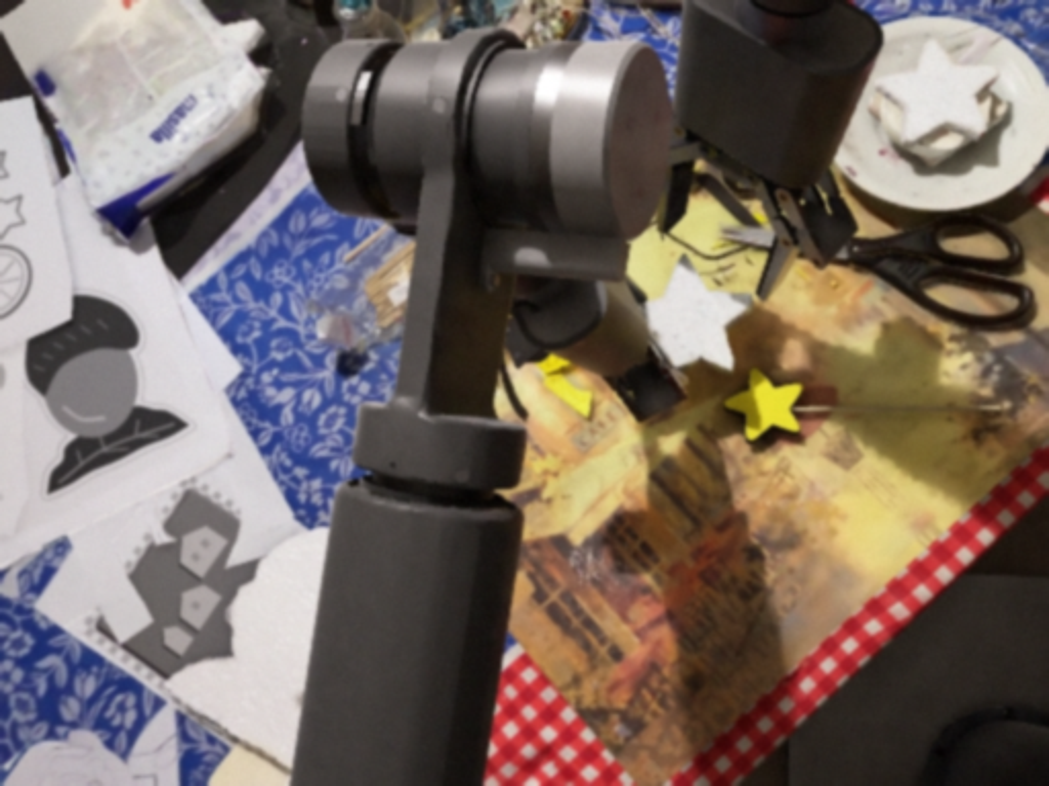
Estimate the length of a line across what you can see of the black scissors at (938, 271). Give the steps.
Actual size: about 7.4 cm
Opposite edges: (921, 306), (967, 213)
Size in the image = sqrt((967 - 921)^2 + (306 - 213)^2) = 104 px
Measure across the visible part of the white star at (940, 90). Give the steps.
Actual size: about 6.7 cm
Opposite edges: (885, 96), (989, 86)
Size in the image = sqrt((989 - 885)^2 + (96 - 86)^2) = 104 px
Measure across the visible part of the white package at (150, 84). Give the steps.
Actual size: about 19.1 cm
Opposite edges: (57, 130), (263, 30)
Size in the image = sqrt((263 - 57)^2 + (130 - 30)^2) = 229 px
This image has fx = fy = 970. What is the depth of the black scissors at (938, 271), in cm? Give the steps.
Distance = focal length * actual size / size in the image = 970 * 7.4 / 104 = 69.0 cm
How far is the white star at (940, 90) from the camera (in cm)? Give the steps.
Distance = focal length * actual size / size in the image = 970 * 6.7 / 104 = 62.5 cm
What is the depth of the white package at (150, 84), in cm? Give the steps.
Distance = focal length * actual size / size in the image = 970 * 19.1 / 229 = 80.9 cm
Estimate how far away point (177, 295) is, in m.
0.769
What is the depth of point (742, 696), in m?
0.616
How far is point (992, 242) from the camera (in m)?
0.663
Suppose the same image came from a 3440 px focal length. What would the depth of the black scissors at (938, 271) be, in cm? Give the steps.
Distance = focal length * actual size / size in the image = 3440 * 7.4 / 104 = 244.8 cm
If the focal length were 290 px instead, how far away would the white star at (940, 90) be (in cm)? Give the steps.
Distance = focal length * actual size / size in the image = 290 * 6.7 / 104 = 18.7 cm
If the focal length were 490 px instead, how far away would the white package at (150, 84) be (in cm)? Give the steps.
Distance = focal length * actual size / size in the image = 490 * 19.1 / 229 = 40.9 cm
